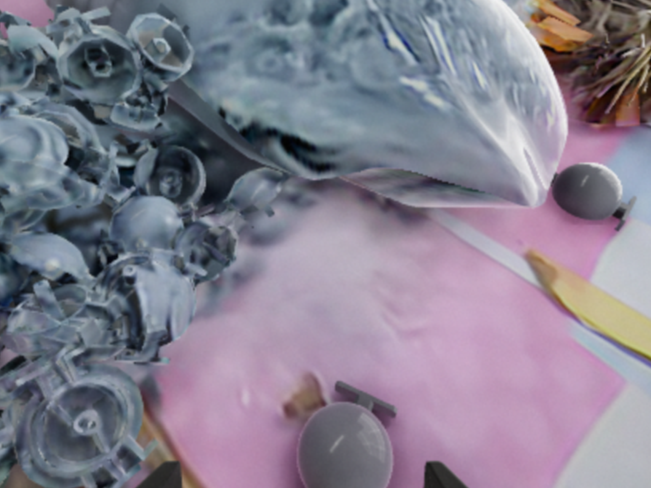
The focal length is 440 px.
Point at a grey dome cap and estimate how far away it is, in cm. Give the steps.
Pixel: (337, 480)
Opposite edges: (299, 438), (388, 483)
Span in pixels = √((388 - 299)² + (483 - 438)²) = 100 px
Actual span ≈ 2.3 cm
Distance = focal length · actual span / span in pixels = 440 · 2.3 / 100 = 10.1 cm
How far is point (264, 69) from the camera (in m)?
0.153
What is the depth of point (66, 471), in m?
0.096
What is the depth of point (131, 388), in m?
0.110
